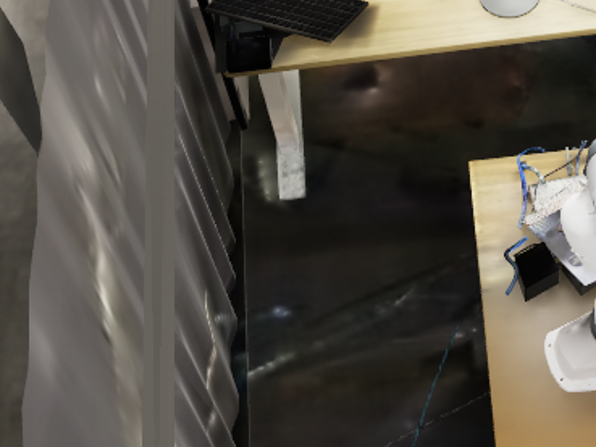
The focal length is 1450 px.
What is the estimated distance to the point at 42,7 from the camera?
15.387 ft

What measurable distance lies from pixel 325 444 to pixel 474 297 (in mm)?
572

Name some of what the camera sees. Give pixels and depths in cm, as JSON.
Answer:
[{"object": "black keyboard", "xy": [325, 13], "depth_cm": 350.0}]

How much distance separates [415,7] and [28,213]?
1446 mm

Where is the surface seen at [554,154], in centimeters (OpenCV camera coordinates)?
(58.9, -16.0, 335.7)

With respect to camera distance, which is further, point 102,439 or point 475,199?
point 475,199

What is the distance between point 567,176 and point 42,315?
5.030 ft

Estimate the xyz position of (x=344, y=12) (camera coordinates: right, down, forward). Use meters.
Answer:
(0.114, -0.512, 3.506)

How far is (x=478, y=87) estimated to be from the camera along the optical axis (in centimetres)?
430.6

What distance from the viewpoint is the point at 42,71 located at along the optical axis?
4.564 meters

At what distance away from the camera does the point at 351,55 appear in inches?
136.52

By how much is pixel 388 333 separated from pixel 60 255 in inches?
71.11

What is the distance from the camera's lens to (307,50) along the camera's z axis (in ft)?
11.458

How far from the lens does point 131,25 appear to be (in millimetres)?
3037

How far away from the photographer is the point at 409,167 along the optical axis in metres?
4.212

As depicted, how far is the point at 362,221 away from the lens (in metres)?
4.148

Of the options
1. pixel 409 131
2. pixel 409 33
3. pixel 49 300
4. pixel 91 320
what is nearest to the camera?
pixel 49 300

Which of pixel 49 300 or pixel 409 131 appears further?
pixel 409 131
